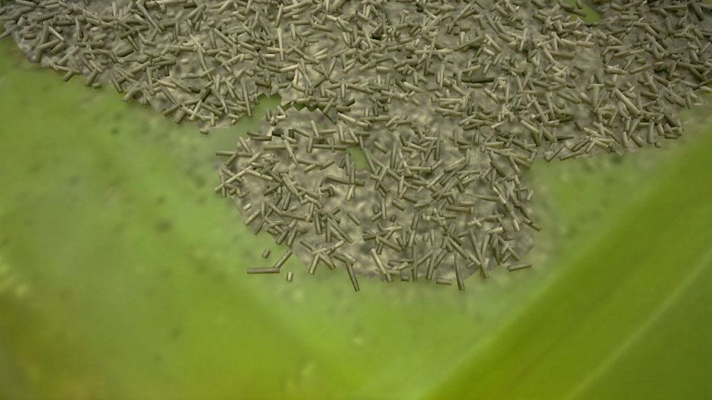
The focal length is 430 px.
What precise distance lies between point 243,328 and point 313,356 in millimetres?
21

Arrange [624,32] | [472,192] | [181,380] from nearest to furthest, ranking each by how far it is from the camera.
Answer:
[181,380] → [472,192] → [624,32]

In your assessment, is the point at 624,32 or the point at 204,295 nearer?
the point at 204,295

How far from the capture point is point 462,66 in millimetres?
160

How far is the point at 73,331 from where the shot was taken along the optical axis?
0.12 m

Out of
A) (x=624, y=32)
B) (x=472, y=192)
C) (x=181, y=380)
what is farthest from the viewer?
(x=624, y=32)

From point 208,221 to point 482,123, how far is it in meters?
0.10

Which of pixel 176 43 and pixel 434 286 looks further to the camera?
pixel 176 43

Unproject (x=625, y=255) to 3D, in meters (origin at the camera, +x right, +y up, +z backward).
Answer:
(0.079, -0.017, -0.127)

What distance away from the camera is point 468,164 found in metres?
0.14

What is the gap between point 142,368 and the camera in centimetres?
11.7

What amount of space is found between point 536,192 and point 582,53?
0.06 metres

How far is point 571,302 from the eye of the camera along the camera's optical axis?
123 mm

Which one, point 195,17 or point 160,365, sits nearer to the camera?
point 160,365

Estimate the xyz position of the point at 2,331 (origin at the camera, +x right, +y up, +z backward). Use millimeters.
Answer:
(-97, -36, -118)

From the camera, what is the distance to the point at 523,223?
13.9 cm

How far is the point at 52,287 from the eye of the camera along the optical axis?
0.12m

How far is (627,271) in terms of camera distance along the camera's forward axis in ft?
0.40

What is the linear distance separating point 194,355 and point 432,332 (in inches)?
2.64

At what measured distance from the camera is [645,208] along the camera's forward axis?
13.9cm

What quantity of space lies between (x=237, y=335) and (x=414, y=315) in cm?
5.1

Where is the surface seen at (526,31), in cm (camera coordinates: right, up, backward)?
(6.6, 6.5, -16.6)

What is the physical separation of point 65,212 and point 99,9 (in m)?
0.08
